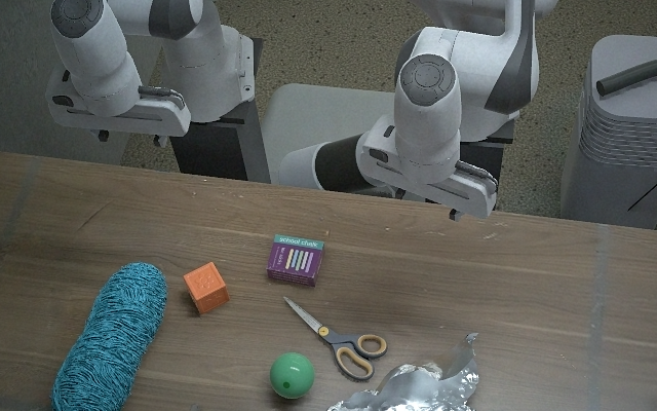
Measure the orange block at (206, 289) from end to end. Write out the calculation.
True span ≈ 7.3 cm
Edges: (196, 269), (216, 307)
Span in pixels = √((216 - 196)² + (307 - 269)²) = 43 px
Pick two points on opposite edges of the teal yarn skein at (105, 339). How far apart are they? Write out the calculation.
True span ≈ 10.0 cm
Edges: (84, 328), (140, 357)
Span in pixels = √((140 - 84)² + (357 - 328)²) = 63 px
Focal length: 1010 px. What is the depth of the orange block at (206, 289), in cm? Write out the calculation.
Depth = focal length · true span / span in pixels = 1010 · 7.3 / 43 = 171.5 cm
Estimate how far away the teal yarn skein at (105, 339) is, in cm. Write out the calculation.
Depth = focal length · true span / span in pixels = 1010 · 10.0 / 63 = 160.3 cm
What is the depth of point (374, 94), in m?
2.55
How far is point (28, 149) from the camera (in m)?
2.35
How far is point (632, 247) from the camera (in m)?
1.71
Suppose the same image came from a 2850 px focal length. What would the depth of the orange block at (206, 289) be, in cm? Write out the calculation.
Depth = focal length · true span / span in pixels = 2850 · 7.3 / 43 = 483.8 cm
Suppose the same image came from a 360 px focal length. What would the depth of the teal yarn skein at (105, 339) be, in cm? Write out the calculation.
Depth = focal length · true span / span in pixels = 360 · 10.0 / 63 = 57.1 cm
